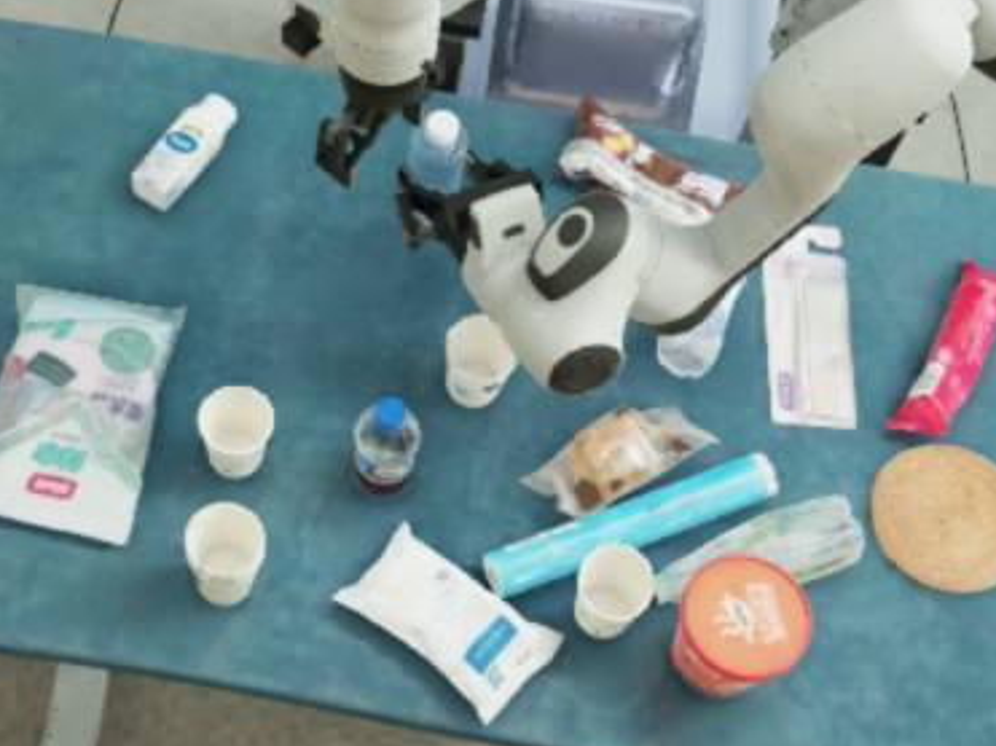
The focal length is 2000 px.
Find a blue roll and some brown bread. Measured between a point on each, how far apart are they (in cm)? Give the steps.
Blue roll: at (688, 497), depth: about 195.3 cm
Brown bread: at (613, 454), depth: about 195.1 cm
Gap across the image: about 8.5 cm
Depth gap = 195.3 - 195.1 = 0.2 cm
Distance = sqrt(gap across the image^2 + depth gap^2) = sqrt(8.5^2 + 0.2^2) = 8.5 cm
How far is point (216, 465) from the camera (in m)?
1.988
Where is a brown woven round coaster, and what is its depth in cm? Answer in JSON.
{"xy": [932, 516], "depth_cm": 199.0}
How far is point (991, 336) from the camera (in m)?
2.081
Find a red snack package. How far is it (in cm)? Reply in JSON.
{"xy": [973, 307], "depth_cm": 207.3}
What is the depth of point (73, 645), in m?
1.913
